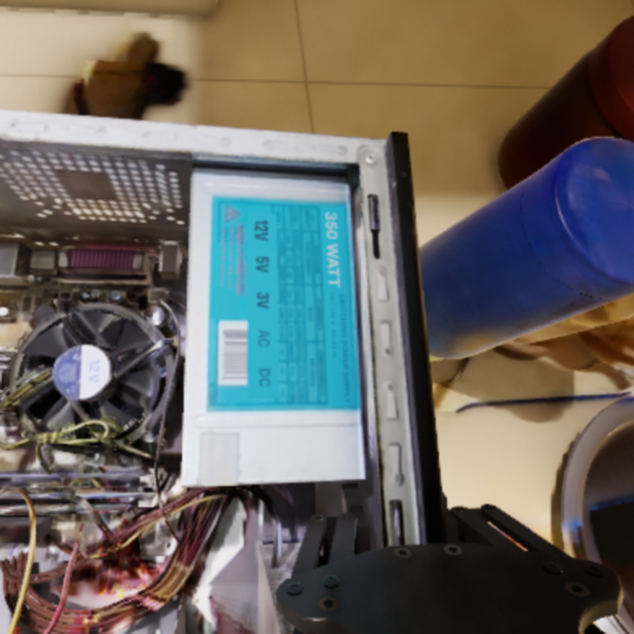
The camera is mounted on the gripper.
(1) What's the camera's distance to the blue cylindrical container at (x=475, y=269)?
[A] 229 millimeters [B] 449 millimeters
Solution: A
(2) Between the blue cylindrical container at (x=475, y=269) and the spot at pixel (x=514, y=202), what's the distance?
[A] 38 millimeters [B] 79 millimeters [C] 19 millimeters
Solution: A
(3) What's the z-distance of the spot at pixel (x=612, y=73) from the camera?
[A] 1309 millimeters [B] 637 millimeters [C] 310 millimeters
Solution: C
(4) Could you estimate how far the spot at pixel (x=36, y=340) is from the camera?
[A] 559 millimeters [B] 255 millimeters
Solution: B
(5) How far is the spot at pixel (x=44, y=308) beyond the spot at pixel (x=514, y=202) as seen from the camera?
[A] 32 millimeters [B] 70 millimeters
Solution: B
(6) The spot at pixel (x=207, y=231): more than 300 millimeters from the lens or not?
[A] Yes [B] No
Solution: B
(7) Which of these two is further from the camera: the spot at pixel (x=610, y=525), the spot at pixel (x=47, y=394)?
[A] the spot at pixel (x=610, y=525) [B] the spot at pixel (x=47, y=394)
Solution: A
